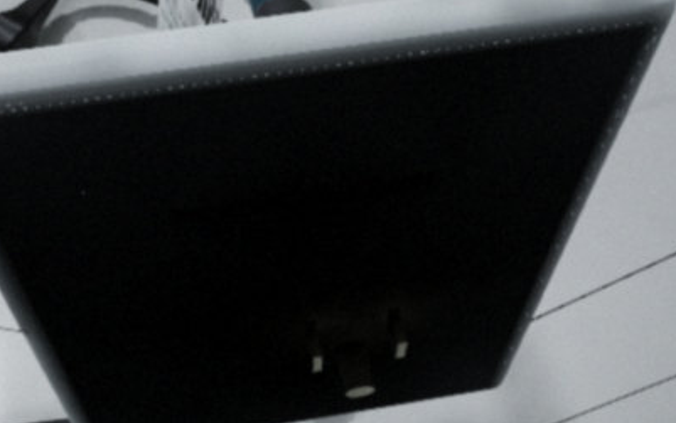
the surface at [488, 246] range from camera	16.7 cm
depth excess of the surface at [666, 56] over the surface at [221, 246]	33.0 cm
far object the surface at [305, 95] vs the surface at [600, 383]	The surface at [600, 383]
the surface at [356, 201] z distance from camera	14.7 cm
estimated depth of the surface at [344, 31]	11.8 cm
